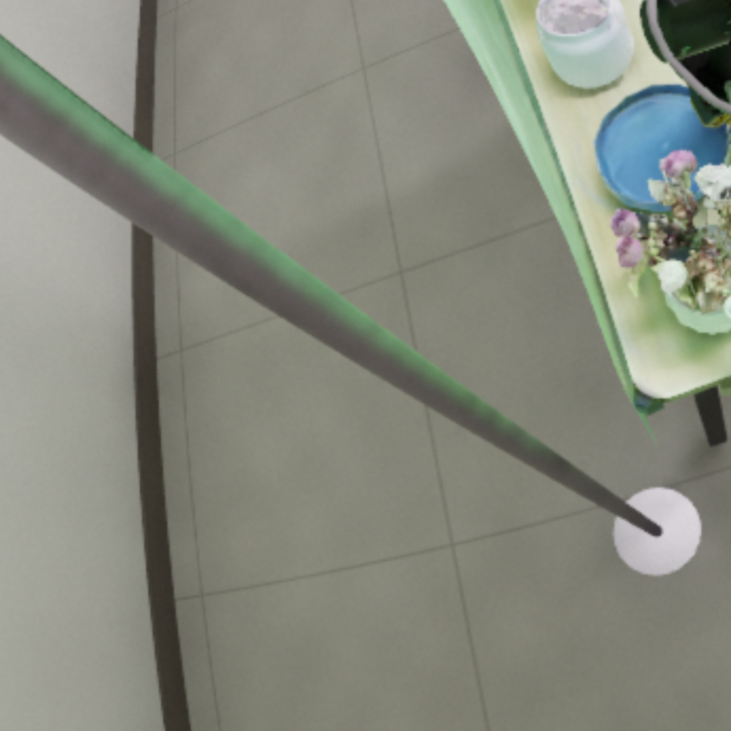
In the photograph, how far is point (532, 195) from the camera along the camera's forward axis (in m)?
1.70

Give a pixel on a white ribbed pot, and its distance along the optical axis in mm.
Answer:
(596, 49), 799 mm

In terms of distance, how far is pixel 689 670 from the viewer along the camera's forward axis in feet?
4.31

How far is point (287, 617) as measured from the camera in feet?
5.54

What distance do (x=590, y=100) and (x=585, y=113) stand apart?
1.7cm

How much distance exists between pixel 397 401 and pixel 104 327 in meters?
0.73

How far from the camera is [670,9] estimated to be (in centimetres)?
55.4

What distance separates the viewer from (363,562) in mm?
1648

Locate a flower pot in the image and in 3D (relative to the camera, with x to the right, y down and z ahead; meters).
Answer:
[715, 255], at (0.314, -0.095, 0.690)

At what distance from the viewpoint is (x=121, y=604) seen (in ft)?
5.49

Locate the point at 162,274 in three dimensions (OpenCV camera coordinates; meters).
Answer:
(-0.537, -0.232, 2.118)

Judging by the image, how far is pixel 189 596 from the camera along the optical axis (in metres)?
1.81

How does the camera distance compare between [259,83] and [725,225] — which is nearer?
[725,225]

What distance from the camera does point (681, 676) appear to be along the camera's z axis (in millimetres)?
1316

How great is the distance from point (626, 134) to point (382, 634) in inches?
44.47

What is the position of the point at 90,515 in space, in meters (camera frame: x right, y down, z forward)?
(-0.583, 0.326, 1.671)

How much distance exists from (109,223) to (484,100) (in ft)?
3.23
